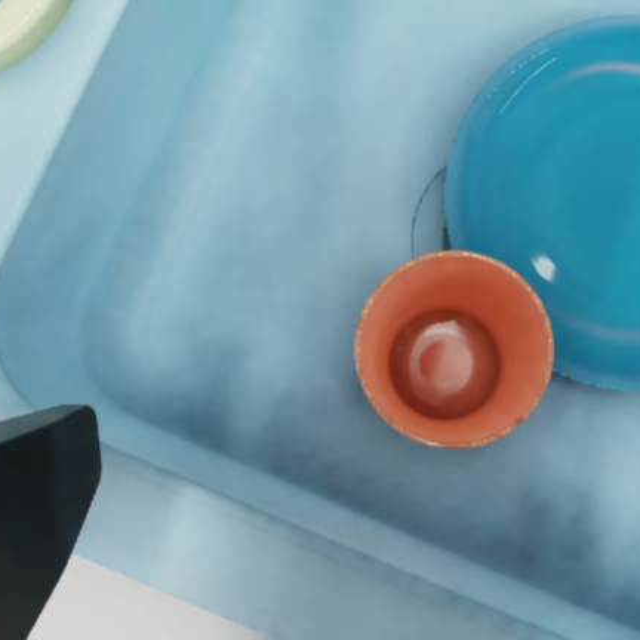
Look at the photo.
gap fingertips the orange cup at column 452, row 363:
11 centimetres.
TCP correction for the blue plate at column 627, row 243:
5 centimetres right; 0 centimetres up.
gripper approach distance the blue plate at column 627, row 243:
12 centimetres.
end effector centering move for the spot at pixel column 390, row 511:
1 centimetre left; 6 centimetres down.
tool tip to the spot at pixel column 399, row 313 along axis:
10 centimetres.
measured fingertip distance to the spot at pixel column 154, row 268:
14 centimetres.
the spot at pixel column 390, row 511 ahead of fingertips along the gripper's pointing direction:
10 centimetres.
